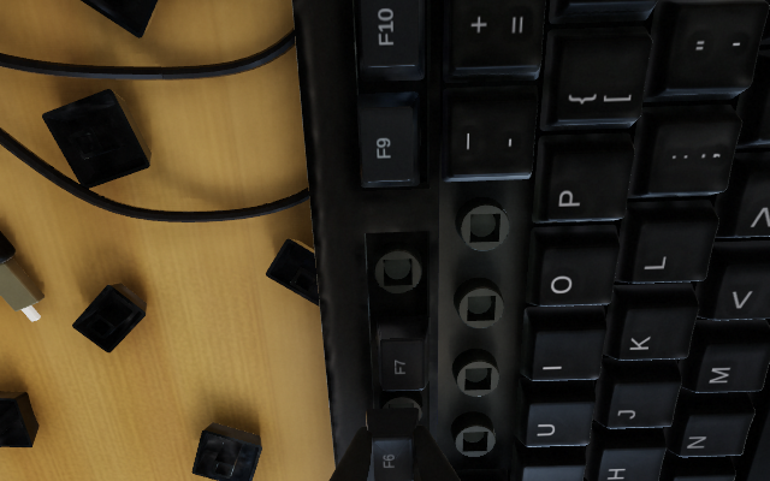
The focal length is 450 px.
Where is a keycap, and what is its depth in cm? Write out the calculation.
Location: (218, 443)
Edge pixels: (198, 446), (257, 462)
Size in pixels = √((257 − 198)² + (462 − 446)²) = 61 px
True size ≈ 1.8 cm
Depth = focal length × true size / size in pixels = 450 × 1.8 / 61 = 13.3 cm
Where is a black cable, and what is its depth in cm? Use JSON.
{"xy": [112, 73], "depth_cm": 9.6}
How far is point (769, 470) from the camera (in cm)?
11.1
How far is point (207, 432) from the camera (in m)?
0.130
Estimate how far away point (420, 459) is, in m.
0.084
